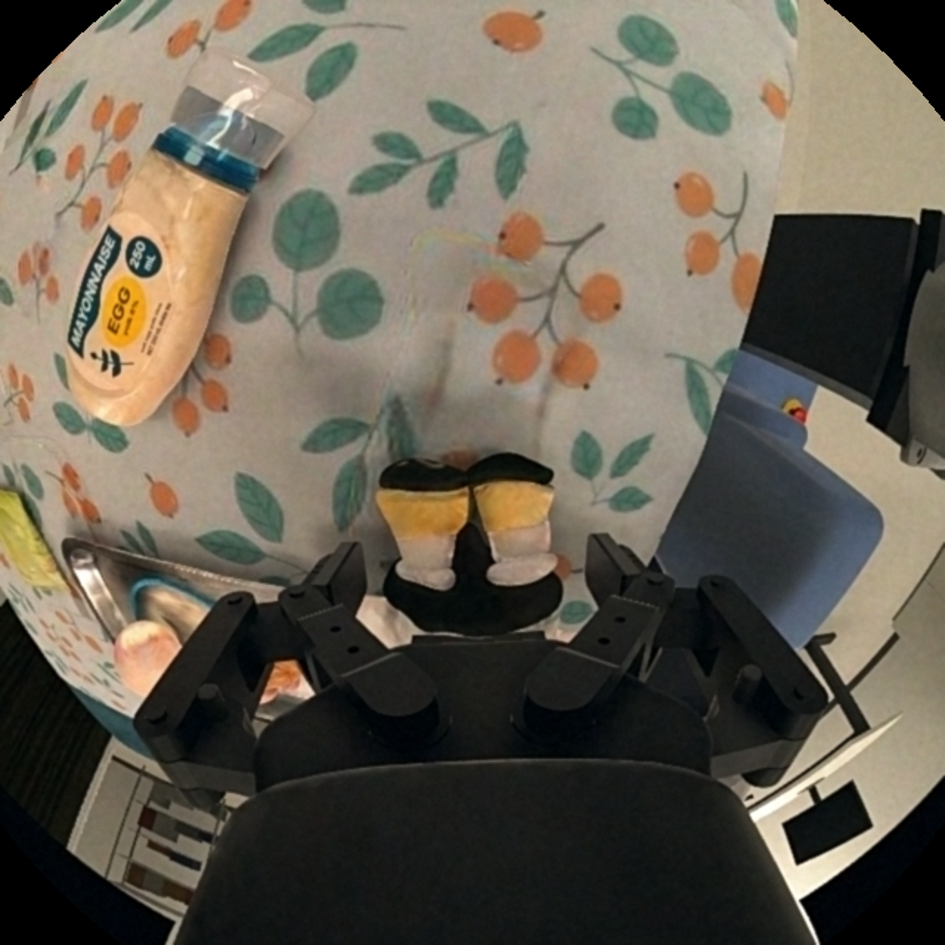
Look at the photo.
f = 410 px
Would a 0.02 m advance of the TCP along its approach vector fall short of the silver metal tray near x=92, y=576?
1) No
2) Yes
2)

vertical offset, wrist-cam image, gripper line to the green packet near x=28, y=560
1) 0.059 m down
2) 0.059 m up
1)

Tell me the along-axis distance from the gripper's tips to the green packet near x=28, y=560.
1) 0.028 m
2) 0.040 m
3) 0.020 m
4) 0.014 m
2)

Does the silver metal tray near x=92, y=576 appear on the left or right relative to the tool tip?
1) right
2) left
2)

nearest to the jaws — point x=815, y=226 or point x=182, y=573?
1) point x=815, y=226
2) point x=182, y=573
2)

What's the approach-axis offset to point x=121, y=672 from the fingertips?
0.015 m

I need to point straight at point x=121, y=672. How much left/right, how much up/down?
1) 0.263 m right, 0.123 m down
2) 0.263 m right, 0.123 m up
3) 0.263 m left, 0.123 m down
4) 0.263 m left, 0.123 m up
3)

Find the left/right offset of the green packet near x=28, y=560 relative to the tips of the gripper.
1) 0.410 m right
2) 0.410 m left
2)

